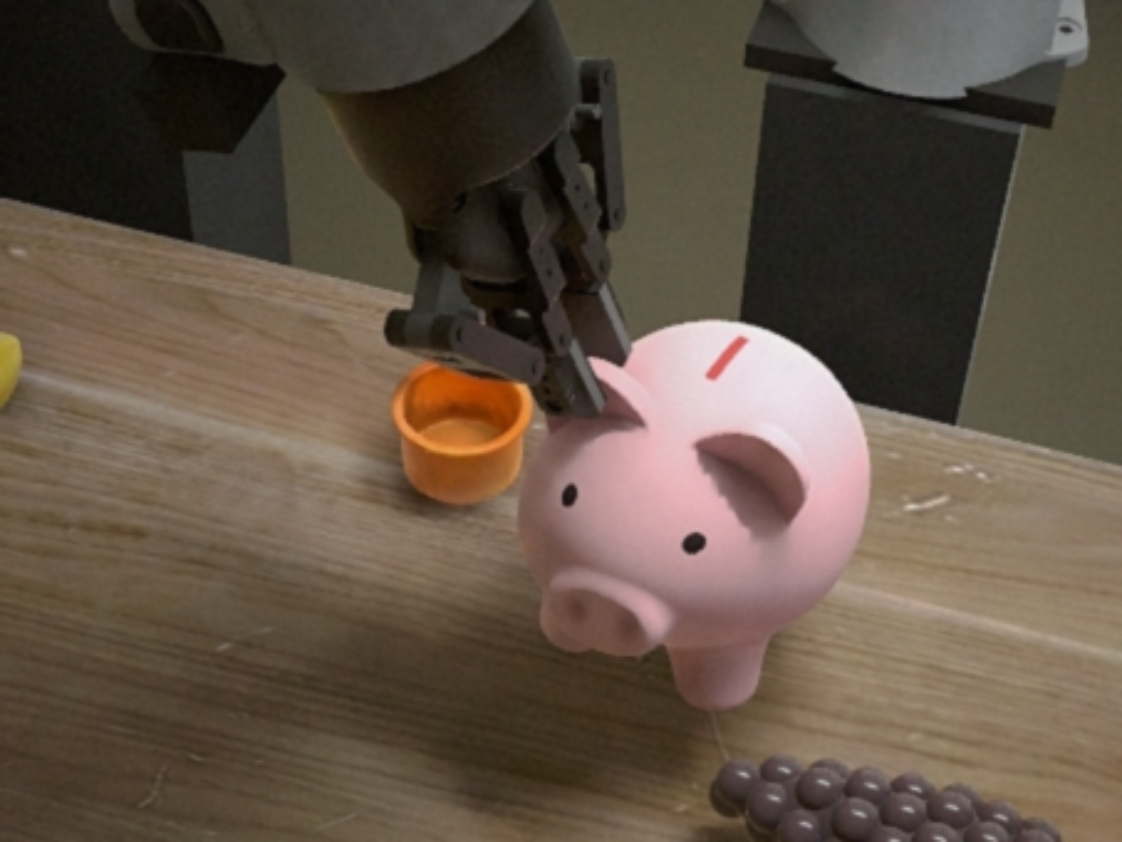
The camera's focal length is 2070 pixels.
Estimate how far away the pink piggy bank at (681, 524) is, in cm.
77.3
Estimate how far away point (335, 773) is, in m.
0.788
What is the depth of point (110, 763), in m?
0.786
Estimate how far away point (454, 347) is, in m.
0.625
